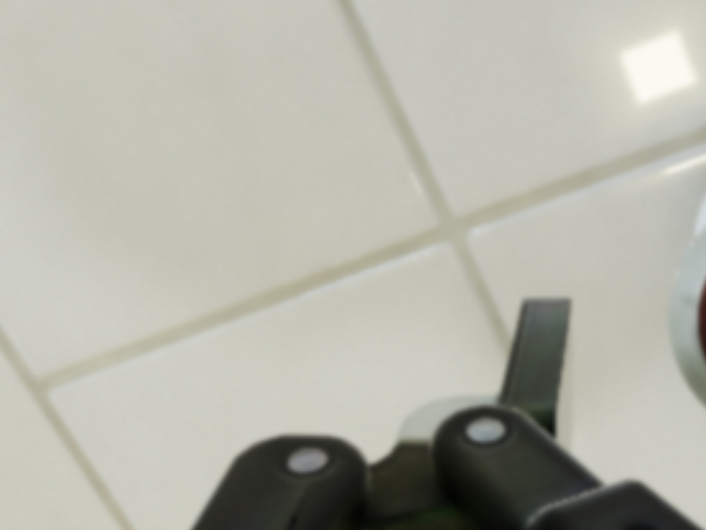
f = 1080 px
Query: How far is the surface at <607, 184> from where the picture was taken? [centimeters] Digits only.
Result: 21.3
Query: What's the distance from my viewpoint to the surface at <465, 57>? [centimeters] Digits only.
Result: 21.1
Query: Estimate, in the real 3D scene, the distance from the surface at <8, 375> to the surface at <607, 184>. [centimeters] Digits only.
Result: 14.2
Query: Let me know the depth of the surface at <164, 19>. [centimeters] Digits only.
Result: 22.3
